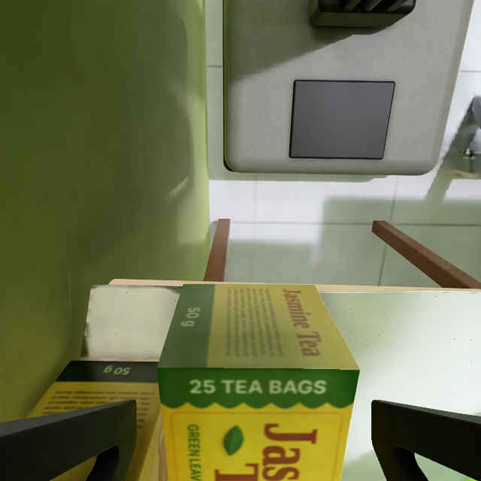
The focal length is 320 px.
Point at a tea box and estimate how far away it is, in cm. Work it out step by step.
Pixel: (221, 352)
Edge pixels: (157, 382), (357, 382)
Size in the image = 357 − 157 = 200 px
Physical size ≈ 6.0 cm
Distance from the camera = focal length × physical size / size in the image = 320 × 6.0 / 200 = 9.6 cm
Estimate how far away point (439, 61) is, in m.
0.609
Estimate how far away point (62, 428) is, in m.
0.061
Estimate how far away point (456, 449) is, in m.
0.063
